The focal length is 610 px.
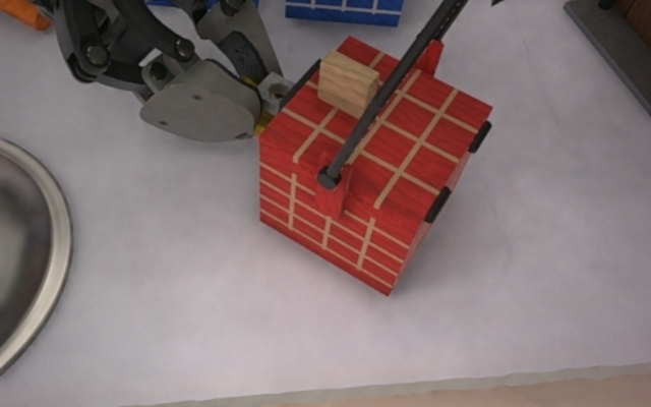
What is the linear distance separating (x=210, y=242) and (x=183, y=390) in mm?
68

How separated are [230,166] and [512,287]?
0.15 m

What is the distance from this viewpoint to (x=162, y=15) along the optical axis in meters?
0.36

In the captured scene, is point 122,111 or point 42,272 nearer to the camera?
point 42,272

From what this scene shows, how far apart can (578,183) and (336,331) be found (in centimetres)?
15.3

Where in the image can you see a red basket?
(378, 162)

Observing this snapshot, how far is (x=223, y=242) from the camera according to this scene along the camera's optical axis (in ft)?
0.93

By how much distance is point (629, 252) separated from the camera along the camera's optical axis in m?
0.30

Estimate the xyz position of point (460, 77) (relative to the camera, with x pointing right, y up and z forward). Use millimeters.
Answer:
(78, 72, 353)

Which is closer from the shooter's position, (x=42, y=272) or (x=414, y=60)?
(x=414, y=60)

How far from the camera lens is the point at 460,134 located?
0.25 metres

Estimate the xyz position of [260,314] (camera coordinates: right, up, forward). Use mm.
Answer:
(-28, -48, 266)

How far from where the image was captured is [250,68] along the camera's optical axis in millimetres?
289

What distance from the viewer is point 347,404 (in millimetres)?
269

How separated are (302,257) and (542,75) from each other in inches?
7.38

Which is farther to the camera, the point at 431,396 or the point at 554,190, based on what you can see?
the point at 554,190

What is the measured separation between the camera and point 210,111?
26.3 centimetres

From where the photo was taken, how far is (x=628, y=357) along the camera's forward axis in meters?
0.27
